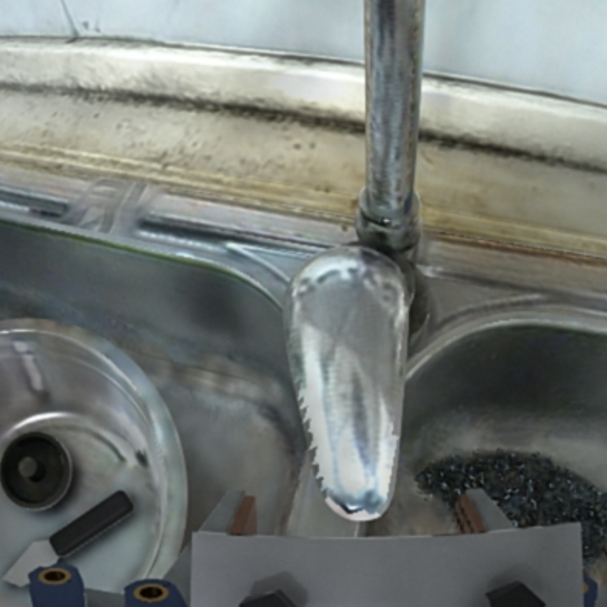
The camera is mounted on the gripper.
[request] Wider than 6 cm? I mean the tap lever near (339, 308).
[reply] no
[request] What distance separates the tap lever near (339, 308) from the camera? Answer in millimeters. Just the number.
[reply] 218
